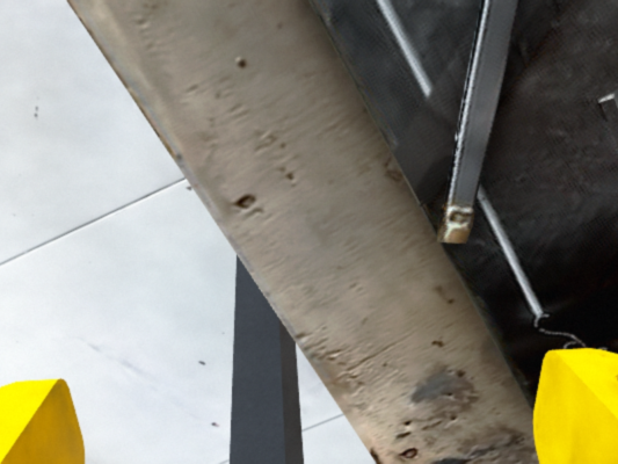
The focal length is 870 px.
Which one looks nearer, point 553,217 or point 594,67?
point 594,67

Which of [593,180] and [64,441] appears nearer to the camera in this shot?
[64,441]

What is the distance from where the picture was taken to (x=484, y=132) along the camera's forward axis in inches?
9.00

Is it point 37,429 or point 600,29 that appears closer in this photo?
point 37,429

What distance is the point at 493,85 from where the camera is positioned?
222 mm

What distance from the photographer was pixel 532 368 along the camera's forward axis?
27.1 centimetres

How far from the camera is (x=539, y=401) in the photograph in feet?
0.323

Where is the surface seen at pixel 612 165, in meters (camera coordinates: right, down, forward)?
(0.083, -0.018, 0.239)

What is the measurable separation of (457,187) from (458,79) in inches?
1.16

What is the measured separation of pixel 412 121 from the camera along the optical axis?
0.229 meters

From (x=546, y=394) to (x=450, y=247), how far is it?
15.4 centimetres

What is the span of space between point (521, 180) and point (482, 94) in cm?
3.0

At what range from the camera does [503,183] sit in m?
0.239

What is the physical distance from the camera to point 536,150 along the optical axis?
23.5 centimetres

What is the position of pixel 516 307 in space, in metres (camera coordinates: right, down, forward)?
(0.062, 0.023, 0.260)

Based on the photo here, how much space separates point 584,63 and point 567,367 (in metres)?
0.154

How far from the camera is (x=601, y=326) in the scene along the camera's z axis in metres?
0.265

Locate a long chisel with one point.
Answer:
(469, 139)
